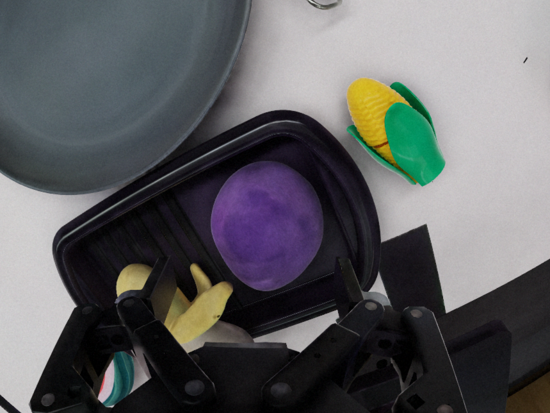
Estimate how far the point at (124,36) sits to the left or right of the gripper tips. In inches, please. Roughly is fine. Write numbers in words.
four inches left
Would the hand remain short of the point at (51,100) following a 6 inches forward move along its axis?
nope
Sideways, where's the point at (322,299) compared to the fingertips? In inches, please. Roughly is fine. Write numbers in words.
two inches right
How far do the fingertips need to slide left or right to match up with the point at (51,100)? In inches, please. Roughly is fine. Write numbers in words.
six inches left
